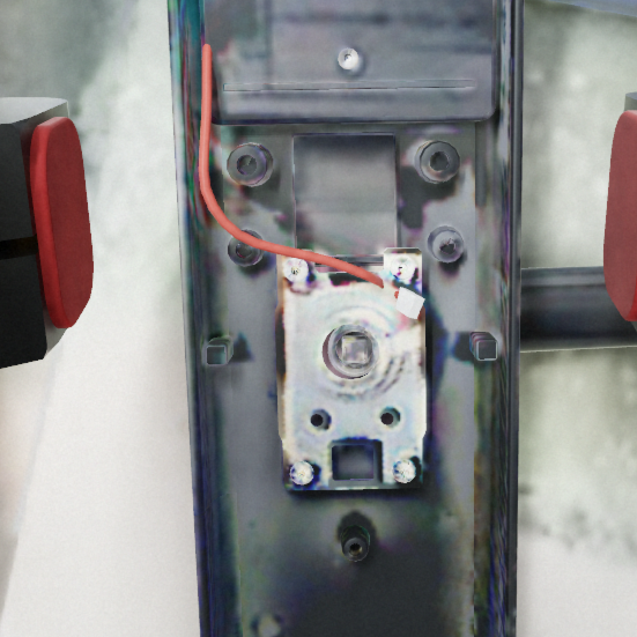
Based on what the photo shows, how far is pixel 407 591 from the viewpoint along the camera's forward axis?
0.702 ft

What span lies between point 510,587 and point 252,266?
9.6cm

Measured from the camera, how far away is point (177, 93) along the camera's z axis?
0.180 meters

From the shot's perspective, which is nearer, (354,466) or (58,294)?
(58,294)

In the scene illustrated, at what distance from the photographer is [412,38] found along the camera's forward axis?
0.179 metres

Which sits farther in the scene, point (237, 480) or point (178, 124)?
point (237, 480)

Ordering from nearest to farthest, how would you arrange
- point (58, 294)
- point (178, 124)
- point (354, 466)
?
point (58, 294)
point (178, 124)
point (354, 466)

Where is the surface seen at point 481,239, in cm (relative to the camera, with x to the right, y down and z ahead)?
(3.8, -1.8, 19.6)

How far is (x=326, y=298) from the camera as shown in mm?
193

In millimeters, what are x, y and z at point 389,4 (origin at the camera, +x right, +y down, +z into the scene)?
(15, -66, 178)

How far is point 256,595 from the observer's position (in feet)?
0.706

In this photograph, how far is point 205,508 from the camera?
199 mm

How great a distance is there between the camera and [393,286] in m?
0.192

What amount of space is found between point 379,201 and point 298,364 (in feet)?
0.136

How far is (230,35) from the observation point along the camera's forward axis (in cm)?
18.0

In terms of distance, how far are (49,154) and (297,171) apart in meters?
0.068

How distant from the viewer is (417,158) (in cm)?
18.8

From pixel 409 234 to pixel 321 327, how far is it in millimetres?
30

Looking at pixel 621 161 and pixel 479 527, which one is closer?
pixel 621 161

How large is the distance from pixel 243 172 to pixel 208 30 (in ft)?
0.100

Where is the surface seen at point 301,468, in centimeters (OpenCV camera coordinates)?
(-0.4, 3.5, 20.0)

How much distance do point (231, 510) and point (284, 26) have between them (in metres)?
0.114

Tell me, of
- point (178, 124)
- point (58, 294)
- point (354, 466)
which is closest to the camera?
point (58, 294)
